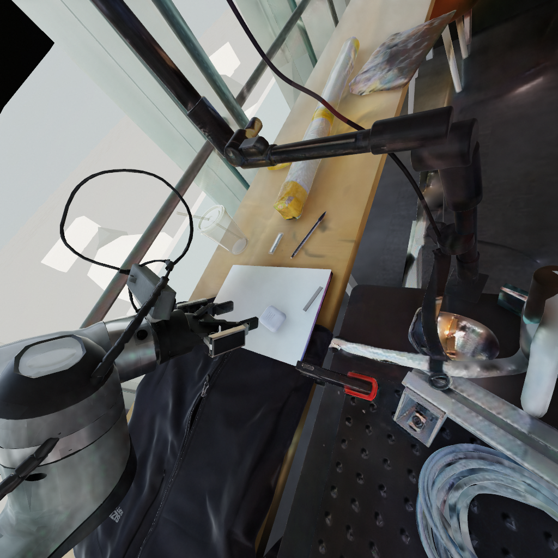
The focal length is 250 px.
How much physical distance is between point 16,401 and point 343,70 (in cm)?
110.9

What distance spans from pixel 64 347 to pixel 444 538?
1.267ft

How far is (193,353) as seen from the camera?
1.896ft

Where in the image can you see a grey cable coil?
[439,504]

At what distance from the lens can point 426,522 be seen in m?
0.235

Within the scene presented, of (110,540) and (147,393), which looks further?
(147,393)

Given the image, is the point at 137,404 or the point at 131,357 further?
the point at 137,404

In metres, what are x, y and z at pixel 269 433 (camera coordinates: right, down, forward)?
(-0.015, 0.238, 0.384)

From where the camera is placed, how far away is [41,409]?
196 mm

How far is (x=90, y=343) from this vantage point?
0.263 meters

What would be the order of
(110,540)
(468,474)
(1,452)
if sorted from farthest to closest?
(110,540), (468,474), (1,452)

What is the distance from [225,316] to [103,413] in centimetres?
36.4

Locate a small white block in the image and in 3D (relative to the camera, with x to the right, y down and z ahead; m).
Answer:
(277, 317), at (-0.003, 0.075, 0.480)

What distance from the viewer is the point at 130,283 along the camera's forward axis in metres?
0.381

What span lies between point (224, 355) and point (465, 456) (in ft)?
1.353

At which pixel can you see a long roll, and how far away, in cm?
(295, 195), 63.1 cm

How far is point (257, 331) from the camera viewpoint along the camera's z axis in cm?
51.5

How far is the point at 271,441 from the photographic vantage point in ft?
1.251

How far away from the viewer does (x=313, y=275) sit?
517mm

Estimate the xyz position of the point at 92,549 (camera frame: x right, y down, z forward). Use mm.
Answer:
(-326, 474, 437)
